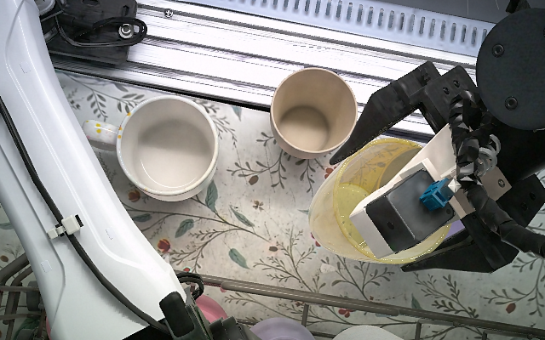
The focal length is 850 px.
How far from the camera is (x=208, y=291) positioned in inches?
32.69

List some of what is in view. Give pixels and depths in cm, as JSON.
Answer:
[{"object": "wire dish rack", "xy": [525, 333], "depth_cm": 68.6}, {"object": "beige cup", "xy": [306, 110], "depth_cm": 85.5}, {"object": "white mug", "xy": [150, 144], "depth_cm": 83.6}]

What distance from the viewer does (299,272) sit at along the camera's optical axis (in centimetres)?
83.8

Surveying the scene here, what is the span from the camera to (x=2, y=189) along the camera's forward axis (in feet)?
1.275

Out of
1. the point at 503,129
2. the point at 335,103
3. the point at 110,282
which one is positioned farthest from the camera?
the point at 335,103

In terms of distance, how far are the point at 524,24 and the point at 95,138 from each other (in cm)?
45.6

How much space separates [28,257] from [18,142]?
0.177ft

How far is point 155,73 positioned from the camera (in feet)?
2.831

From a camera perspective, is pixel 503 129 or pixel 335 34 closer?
pixel 503 129

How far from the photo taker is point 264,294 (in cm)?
62.6

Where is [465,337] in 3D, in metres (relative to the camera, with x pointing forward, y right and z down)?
(0.839, 0.191, 0.165)

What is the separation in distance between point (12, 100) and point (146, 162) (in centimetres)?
44.8

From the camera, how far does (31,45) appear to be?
0.391 m

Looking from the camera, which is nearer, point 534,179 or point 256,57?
point 534,179

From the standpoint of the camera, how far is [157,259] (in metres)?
0.410

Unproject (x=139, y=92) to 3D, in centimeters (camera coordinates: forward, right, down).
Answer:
(85.1, -13.4, -7.8)

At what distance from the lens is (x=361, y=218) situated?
461mm

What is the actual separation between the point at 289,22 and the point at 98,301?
0.532 meters
